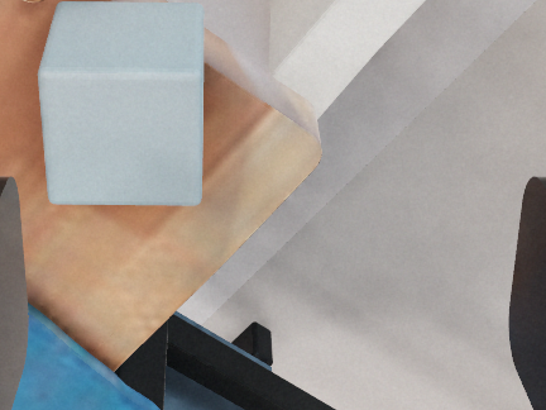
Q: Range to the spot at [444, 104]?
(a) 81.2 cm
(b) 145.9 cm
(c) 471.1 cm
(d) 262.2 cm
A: a
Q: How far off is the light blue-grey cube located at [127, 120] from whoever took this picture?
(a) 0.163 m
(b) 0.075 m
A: a
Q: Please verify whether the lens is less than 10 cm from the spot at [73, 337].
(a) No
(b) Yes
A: a
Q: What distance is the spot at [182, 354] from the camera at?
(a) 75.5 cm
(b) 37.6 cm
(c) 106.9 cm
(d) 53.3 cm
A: a
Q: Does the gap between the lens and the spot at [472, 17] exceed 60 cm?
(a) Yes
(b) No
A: a
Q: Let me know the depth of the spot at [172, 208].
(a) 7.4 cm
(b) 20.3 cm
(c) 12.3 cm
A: b
